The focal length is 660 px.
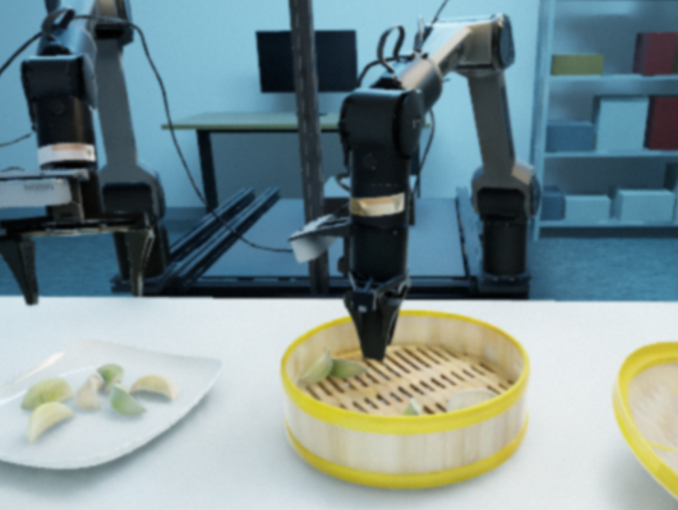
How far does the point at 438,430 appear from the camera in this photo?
0.554 metres

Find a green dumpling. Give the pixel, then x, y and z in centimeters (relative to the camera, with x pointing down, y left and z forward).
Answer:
[46,392], at (15.2, 31.8, 74.2)

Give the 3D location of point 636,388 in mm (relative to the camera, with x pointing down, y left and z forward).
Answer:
(125, -280, 584)

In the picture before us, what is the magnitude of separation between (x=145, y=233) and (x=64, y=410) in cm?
20.3

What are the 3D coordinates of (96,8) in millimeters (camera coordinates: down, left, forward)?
(-305, 300, 896)

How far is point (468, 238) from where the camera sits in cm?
132.3

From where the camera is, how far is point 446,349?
30.99 inches

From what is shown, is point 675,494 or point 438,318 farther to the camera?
point 438,318

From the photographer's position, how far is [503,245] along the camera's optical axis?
3.289 feet

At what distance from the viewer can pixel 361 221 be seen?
2.049 ft

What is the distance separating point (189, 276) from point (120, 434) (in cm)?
55.6

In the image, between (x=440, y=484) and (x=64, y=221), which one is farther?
(x=64, y=221)

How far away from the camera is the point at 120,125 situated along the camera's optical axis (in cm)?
103.9

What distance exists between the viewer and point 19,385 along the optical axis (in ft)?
2.580

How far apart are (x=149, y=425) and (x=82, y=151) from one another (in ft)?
0.974

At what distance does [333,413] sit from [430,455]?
9.4cm

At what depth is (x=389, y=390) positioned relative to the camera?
695 mm

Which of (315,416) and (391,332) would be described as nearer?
(315,416)
